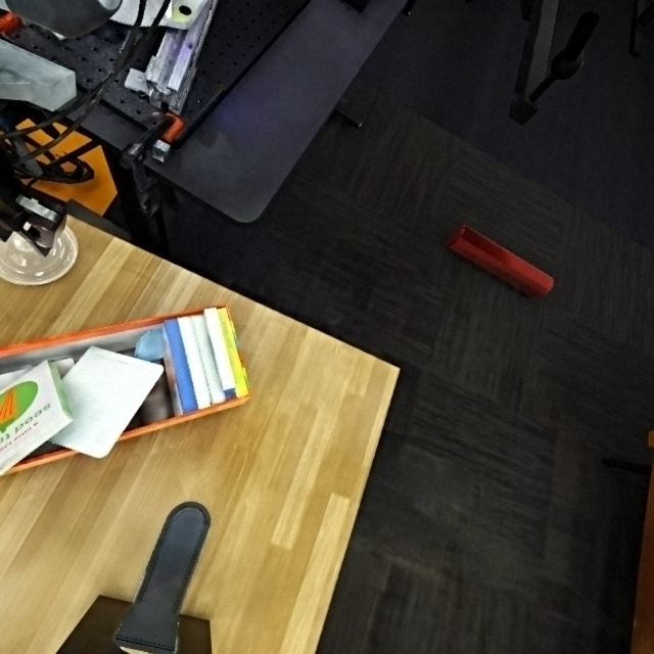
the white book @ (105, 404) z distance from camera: 363 mm
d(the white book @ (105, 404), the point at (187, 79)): 476 mm
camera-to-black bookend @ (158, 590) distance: 410 mm
